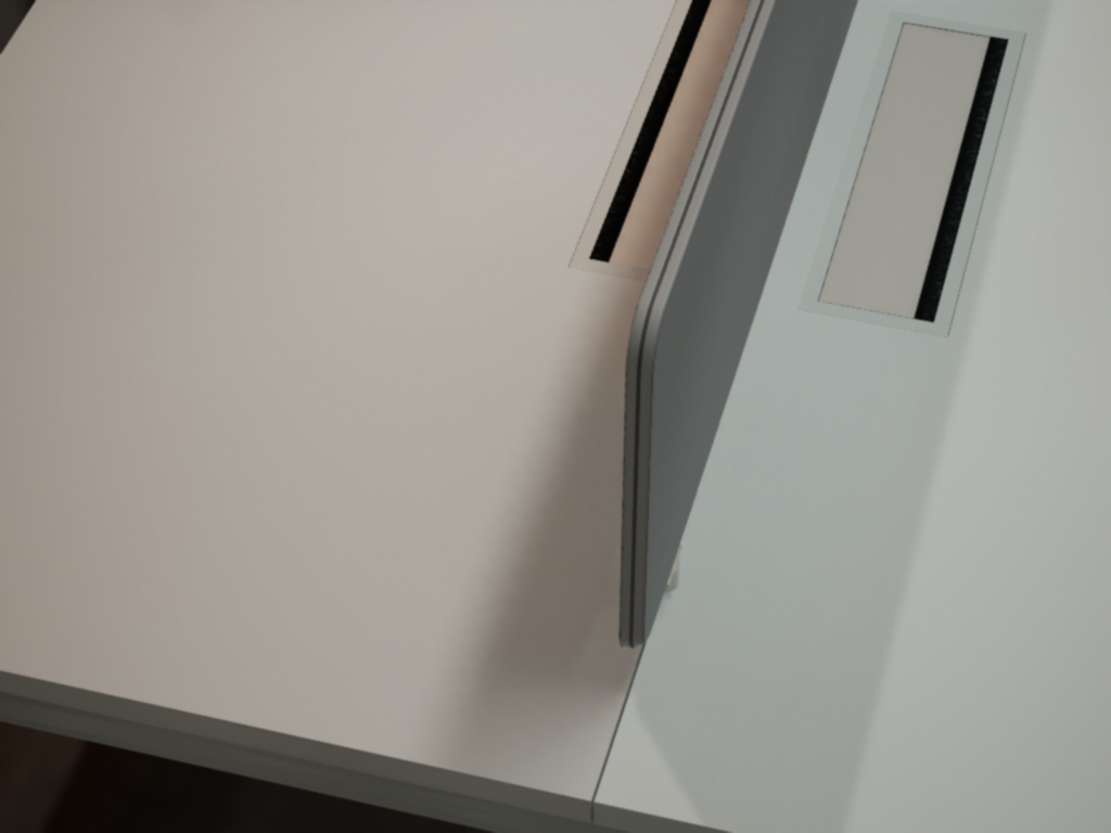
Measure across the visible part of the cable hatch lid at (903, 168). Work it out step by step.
Physical span: about 7.7 cm
Edge pixels: (862, 157), (951, 181)
Apparent span = sqrt((951 - 862)^2 + (181 - 157)^2) = 92 px
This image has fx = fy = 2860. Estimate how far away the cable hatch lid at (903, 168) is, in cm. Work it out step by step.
Distance = focal length * physical span / apparent span = 2860 * 7.7 / 92 = 239.4 cm
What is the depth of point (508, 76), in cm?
246.0
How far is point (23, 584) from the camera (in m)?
2.058
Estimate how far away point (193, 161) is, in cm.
238.3
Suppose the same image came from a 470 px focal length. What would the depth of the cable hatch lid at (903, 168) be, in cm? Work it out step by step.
Distance = focal length * physical span / apparent span = 470 * 7.7 / 92 = 39.3 cm
